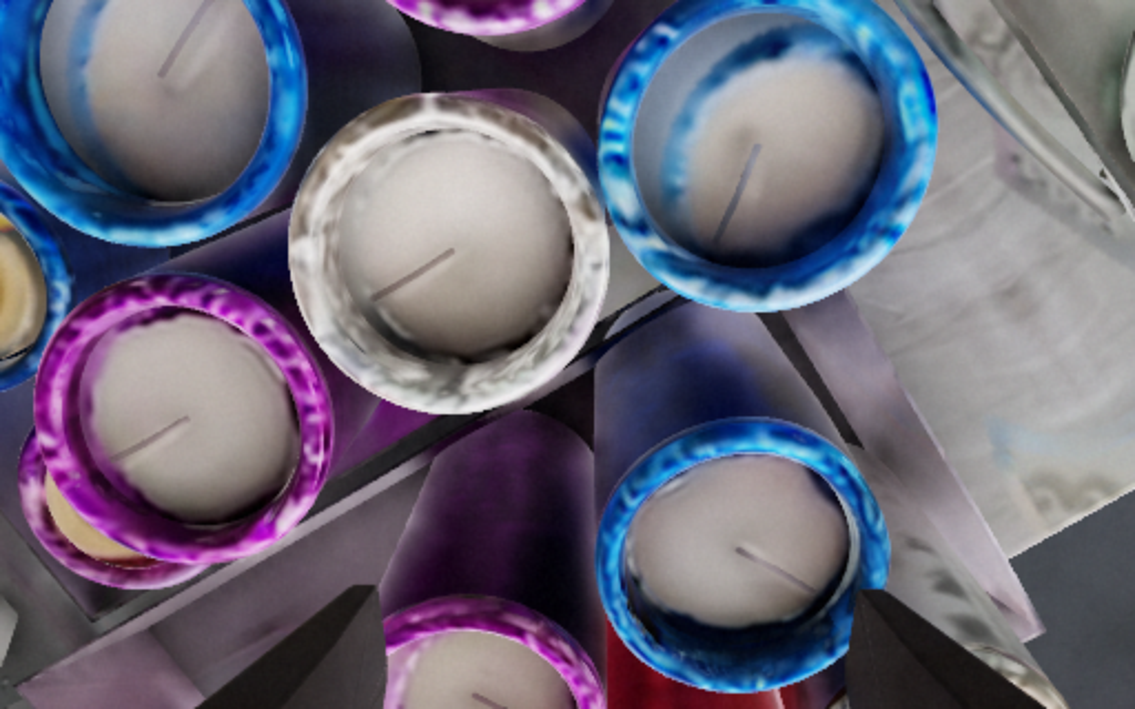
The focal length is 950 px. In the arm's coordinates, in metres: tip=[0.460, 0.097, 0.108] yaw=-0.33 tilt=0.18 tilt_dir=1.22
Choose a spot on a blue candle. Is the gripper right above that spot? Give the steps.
Blue candle: pixel (699, 417)
Going straight down, the gripper lands at: (605, 346)
Error right in the image: about 0.016 m
Error up in the image: about 0.006 m (measured in the arm's xy plane; from this camera angle, the point appears below the landing spot)
Image right, in the arm's axes = (cos(yaw), sin(yaw)) = (cos(-0.33), sin(-0.33)) = (0.946, -0.324)
Image up, in the arm's axes = (-sin(yaw), cos(yaw)) = (0.324, 0.946)
Move = error right * image right + error up * image up = 0.016 * (0.946, -0.324) + 0.006 * (0.324, 0.946) = (0.017, 0.000) m
New position = tip + move = (0.460, 0.097) + (0.017, 0.000) = (0.477, 0.097) m
Length of the move = sqrt(0.017^2 + 0.000^2) = 0.017 m
Lined up (within 0.02 m)? 0.017 < 0.02, so yes
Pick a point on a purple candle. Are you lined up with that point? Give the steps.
Purple candle: pixel (198, 424)
Going straight down, the gripper lands at: (605, 346)
Error right in the image: about -0.072 m
Error up in the image: about 0.005 m (measured in the arm's xy plane; from this camera angle, the point appears below the landing spot)
Image right, in the arm's axes = (cos(yaw), sin(yaw)) = (cos(-0.33), sin(-0.33)) = (0.946, -0.324)
Image up, in the arm's axes = (-sin(yaw), cos(yaw)) = (0.324, 0.946)
Move = error right * image right + error up * image up = -0.072 * (0.946, -0.324) + 0.005 * (0.324, 0.946) = (-0.066, 0.028) m
New position = tip + move = (0.460, 0.097) + (-0.066, 0.028) = (0.394, 0.125) m
Length of the move = sqrt((-0.066)^2 + 0.028^2) = 0.072 m
Lined up (within 0.02 m)? 0.072 >= 0.02, so no
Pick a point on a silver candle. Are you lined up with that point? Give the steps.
Silver candle: pixel (437, 260)
Going straight down, the gripper lands at: (605, 346)
Error right in the image: about -0.029 m
Error up in the image: about 0.033 m
Image right, in the arm's axes = (cos(yaw), sin(yaw)) = (cos(-0.33), sin(-0.33)) = (0.946, -0.324)
Image up, in the arm's axes = (-sin(yaw), cos(yaw)) = (0.324, 0.946)
Move = error right * image right + error up * image up = -0.029 * (0.946, -0.324) + 0.033 * (0.324, 0.946) = (-0.017, 0.041) m
New position = tip + move = (0.460, 0.097) + (-0.017, 0.041) = (0.443, 0.138) m
Length of the move = sqrt((-0.017)^2 + 0.041^2) = 0.044 m
Lined up (within 0.02 m)? 0.044 >= 0.02, so no
